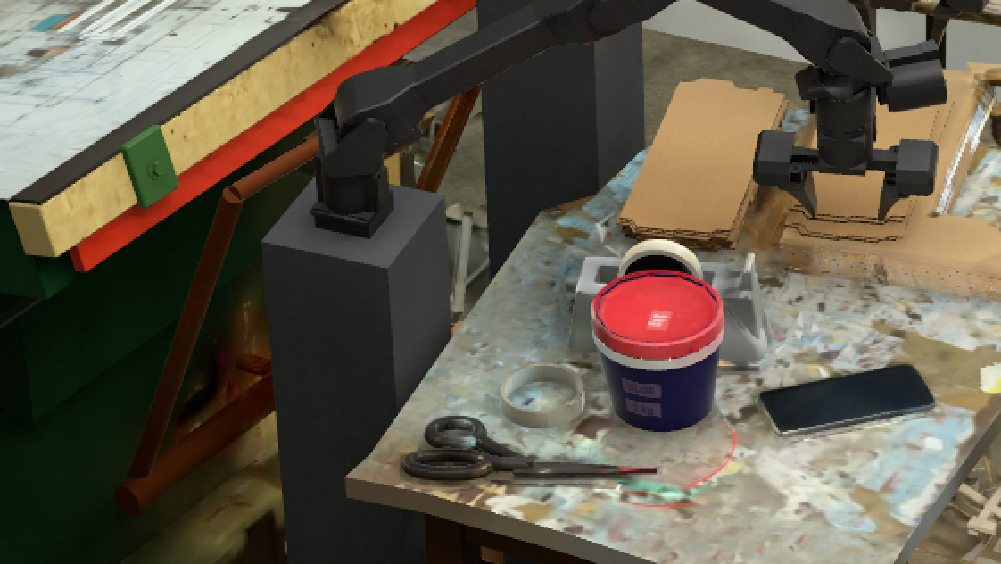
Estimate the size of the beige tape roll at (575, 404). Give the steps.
Real size ≈ 8.4 cm
Edge pixels: (499, 395), (583, 395)
Size in pixels = 583 - 499 = 84 px
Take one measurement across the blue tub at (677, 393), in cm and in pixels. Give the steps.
Real size ≈ 10.9 cm
Edge pixels: (607, 382), (717, 379)
Size in pixels = sqrt((717 - 607)^2 + (382 - 379)^2) = 110 px
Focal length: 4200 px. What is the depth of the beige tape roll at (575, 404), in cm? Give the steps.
Distance from the camera = focal length * real size / size in pixels = 4200 * 8.4 / 84 = 420.0 cm
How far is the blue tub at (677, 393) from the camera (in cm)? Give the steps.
Distance from the camera = focal length * real size / size in pixels = 4200 * 10.9 / 110 = 416.2 cm
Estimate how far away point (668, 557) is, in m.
4.008
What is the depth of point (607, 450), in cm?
415.3
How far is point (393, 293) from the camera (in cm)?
419.8
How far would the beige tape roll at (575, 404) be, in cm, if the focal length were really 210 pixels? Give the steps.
Distance from the camera = focal length * real size / size in pixels = 210 * 8.4 / 84 = 21.0 cm
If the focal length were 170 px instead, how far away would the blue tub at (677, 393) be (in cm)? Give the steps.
Distance from the camera = focal length * real size / size in pixels = 170 * 10.9 / 110 = 16.8 cm
